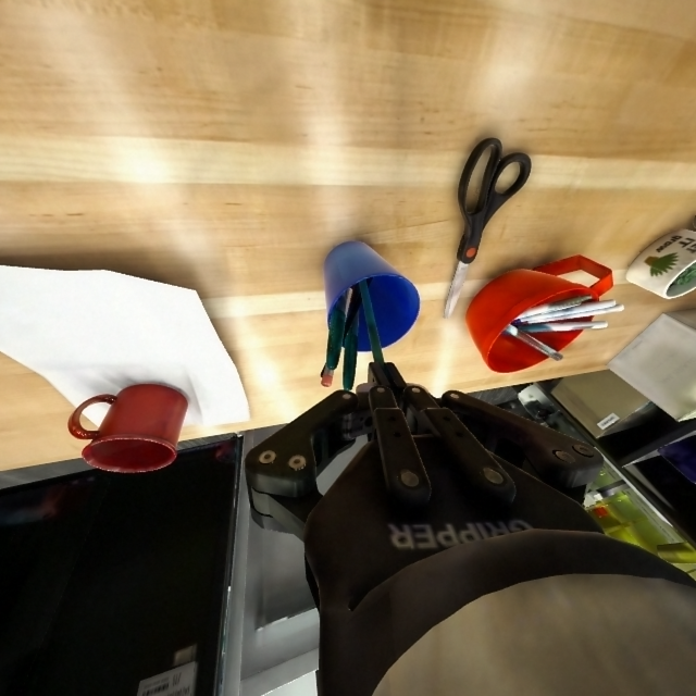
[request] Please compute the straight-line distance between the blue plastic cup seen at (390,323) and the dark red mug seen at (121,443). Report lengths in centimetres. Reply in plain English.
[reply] The real-world distance between the blue plastic cup seen at (390,323) and the dark red mug seen at (121,443) is approximately 37.9 centimetres.
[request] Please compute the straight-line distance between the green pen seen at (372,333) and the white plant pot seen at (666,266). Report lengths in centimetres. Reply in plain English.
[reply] The real-world distance between the green pen seen at (372,333) and the white plant pot seen at (666,266) is approximately 45.2 centimetres.
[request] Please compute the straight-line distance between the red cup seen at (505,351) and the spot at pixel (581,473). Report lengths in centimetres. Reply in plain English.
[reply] The real-world distance between the red cup seen at (505,351) and the spot at pixel (581,473) is approximately 33.6 centimetres.
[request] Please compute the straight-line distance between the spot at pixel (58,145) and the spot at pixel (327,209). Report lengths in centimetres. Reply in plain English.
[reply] The real-world distance between the spot at pixel (58,145) and the spot at pixel (327,209) is approximately 19.0 centimetres.
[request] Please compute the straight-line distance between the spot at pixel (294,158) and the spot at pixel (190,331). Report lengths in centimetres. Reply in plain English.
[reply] The real-world distance between the spot at pixel (294,158) and the spot at pixel (190,331) is approximately 18.9 centimetres.
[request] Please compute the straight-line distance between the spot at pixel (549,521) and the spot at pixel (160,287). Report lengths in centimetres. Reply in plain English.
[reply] The real-world distance between the spot at pixel (549,521) and the spot at pixel (160,287) is approximately 26.7 centimetres.
